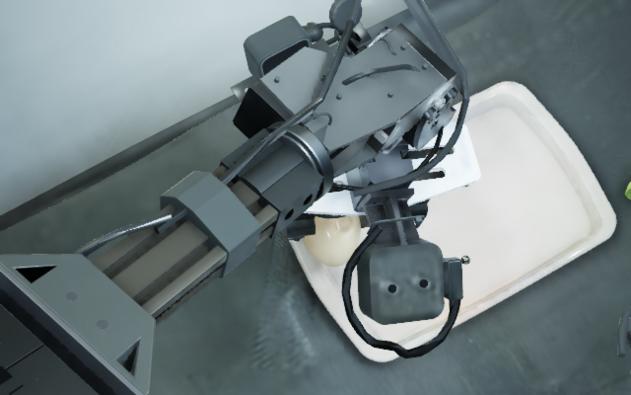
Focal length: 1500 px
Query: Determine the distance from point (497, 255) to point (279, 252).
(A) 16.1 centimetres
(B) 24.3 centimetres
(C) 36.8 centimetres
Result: A
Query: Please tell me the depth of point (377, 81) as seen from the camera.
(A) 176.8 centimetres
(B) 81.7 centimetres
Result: B
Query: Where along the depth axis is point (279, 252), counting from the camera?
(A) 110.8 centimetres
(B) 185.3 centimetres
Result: A
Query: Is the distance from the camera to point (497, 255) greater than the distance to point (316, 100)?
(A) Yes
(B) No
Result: A
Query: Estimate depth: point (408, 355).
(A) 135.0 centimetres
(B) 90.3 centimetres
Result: B
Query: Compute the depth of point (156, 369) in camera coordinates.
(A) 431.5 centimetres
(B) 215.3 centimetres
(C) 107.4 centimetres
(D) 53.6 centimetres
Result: C
